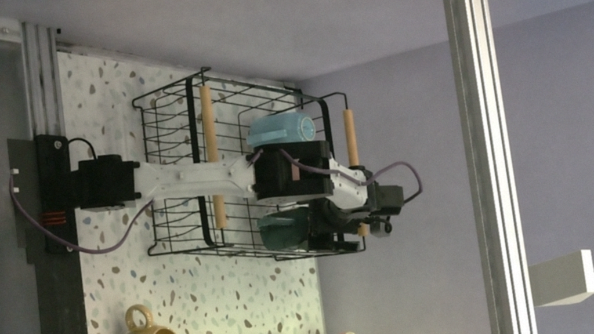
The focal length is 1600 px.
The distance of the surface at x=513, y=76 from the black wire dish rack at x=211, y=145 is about 0.67 m.
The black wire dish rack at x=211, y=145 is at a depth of 2.73 m.
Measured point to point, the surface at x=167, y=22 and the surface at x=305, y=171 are 0.38 m apart.
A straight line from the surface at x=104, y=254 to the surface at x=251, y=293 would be 0.41 m long.
